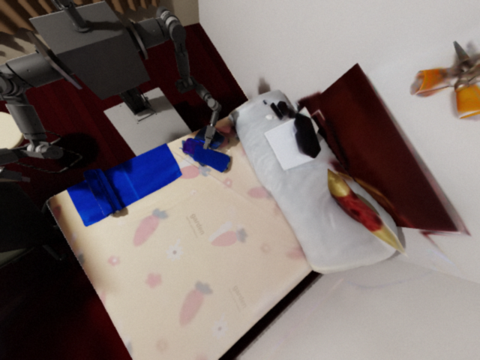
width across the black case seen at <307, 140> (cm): 16.5
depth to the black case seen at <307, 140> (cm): 107.7
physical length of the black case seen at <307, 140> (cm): 37.0
